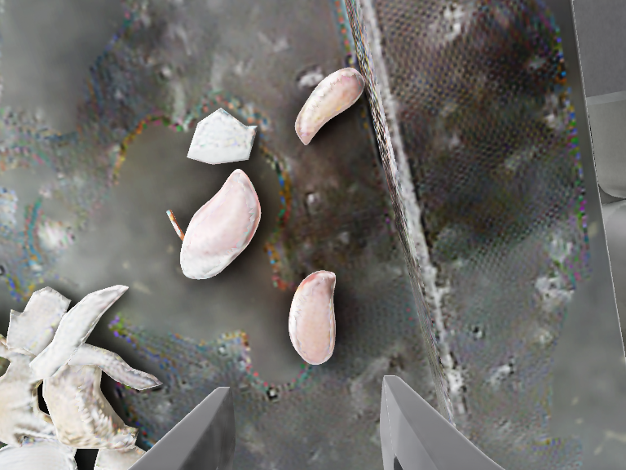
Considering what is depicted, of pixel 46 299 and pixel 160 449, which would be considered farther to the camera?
pixel 46 299

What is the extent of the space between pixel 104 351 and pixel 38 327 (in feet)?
0.072

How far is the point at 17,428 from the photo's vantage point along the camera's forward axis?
13.7 cm

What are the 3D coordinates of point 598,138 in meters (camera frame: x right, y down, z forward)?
(0.469, -0.159, 0.711)

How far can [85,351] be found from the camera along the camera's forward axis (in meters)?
0.133

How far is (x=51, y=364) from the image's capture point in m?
0.128

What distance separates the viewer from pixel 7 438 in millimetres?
136

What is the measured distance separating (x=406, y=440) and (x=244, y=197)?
7.4 cm

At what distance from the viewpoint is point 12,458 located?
0.142m

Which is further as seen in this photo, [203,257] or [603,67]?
[603,67]

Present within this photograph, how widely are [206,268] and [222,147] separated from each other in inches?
1.35

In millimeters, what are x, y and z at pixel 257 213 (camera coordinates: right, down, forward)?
(-16, -6, 122)

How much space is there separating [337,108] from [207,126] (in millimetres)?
37

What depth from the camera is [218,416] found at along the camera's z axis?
7.6 centimetres

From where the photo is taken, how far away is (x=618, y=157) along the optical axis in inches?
26.64

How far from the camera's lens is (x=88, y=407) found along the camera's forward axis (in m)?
0.133

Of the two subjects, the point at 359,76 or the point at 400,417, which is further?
the point at 359,76
